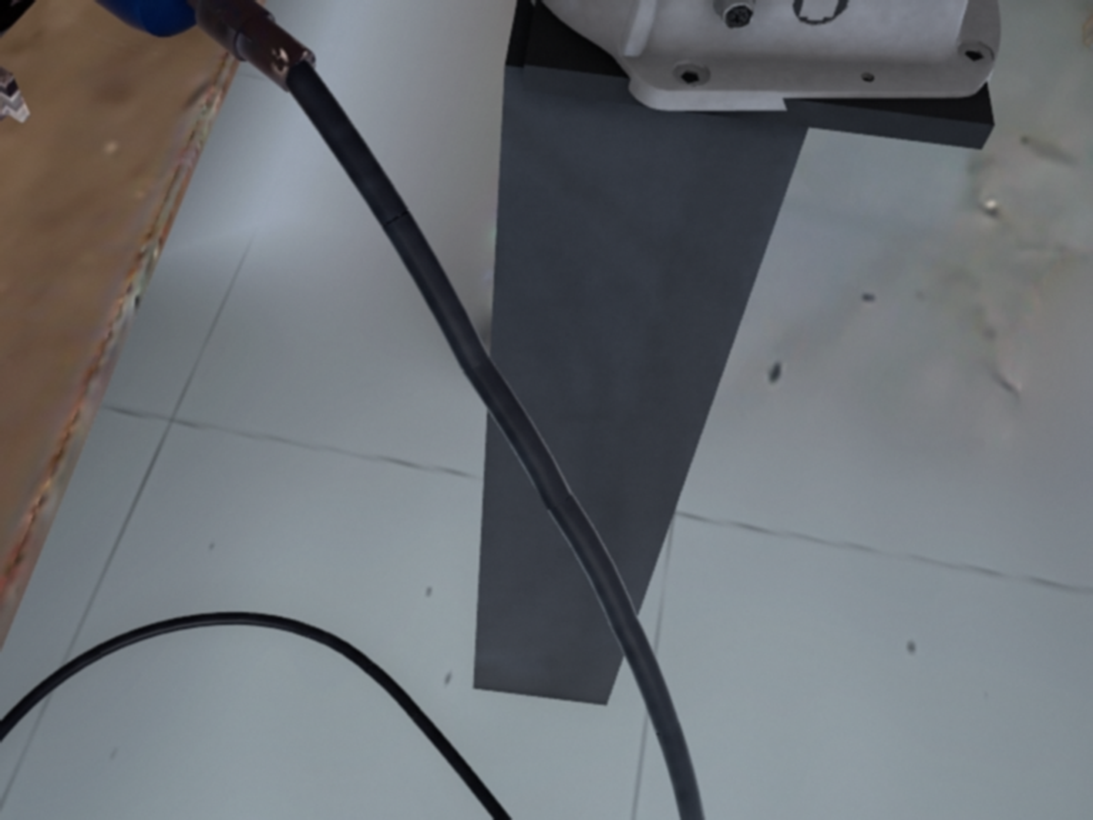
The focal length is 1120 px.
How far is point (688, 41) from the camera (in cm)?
48.0
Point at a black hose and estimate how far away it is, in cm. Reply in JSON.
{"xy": [619, 619], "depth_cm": 53.3}
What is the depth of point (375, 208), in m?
0.470
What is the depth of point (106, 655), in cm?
114.9
